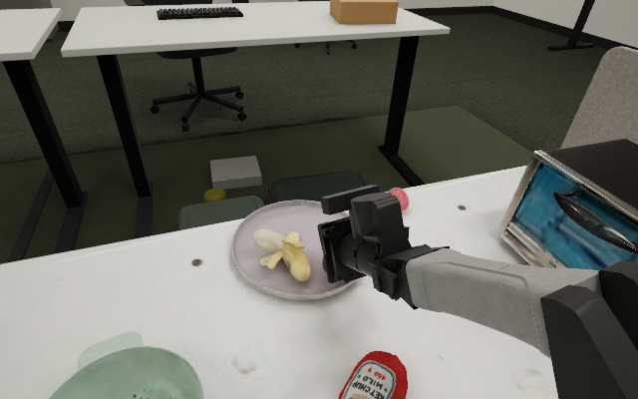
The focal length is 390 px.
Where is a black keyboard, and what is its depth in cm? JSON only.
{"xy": [235, 12], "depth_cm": 172.0}
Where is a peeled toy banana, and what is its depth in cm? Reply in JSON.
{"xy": [261, 238], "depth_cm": 70.0}
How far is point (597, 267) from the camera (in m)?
0.622
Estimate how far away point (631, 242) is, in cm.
53.6
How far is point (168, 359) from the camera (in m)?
0.486
